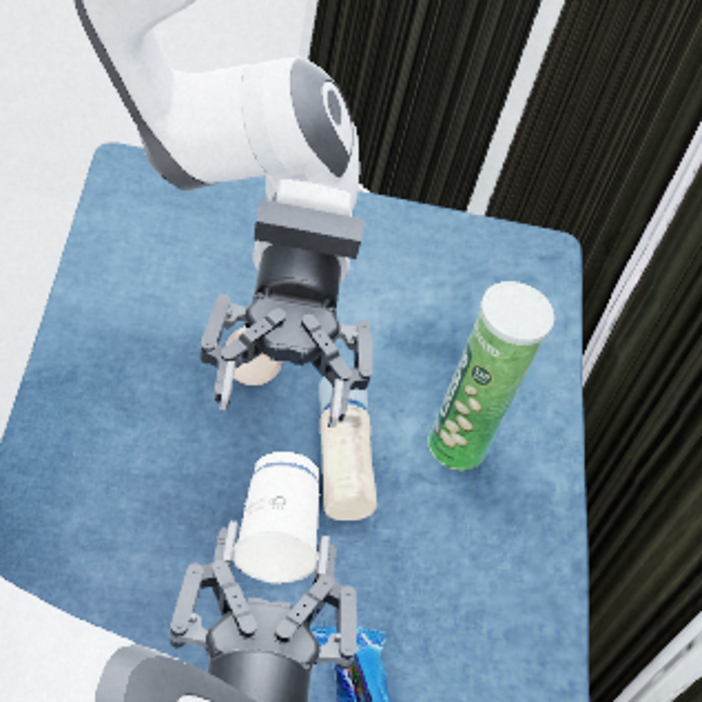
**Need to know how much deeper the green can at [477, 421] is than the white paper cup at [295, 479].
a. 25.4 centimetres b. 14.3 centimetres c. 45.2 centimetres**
a

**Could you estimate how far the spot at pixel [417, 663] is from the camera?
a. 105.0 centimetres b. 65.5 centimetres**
a

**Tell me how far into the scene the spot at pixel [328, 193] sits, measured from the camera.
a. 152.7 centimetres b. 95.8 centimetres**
b

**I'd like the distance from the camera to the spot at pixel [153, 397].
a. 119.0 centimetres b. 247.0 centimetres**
a

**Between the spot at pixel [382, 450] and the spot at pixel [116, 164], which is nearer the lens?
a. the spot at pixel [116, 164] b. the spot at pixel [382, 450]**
b

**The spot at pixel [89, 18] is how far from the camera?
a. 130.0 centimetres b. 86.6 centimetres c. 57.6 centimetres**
b

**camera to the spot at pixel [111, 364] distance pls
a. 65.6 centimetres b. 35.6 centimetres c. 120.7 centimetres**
c

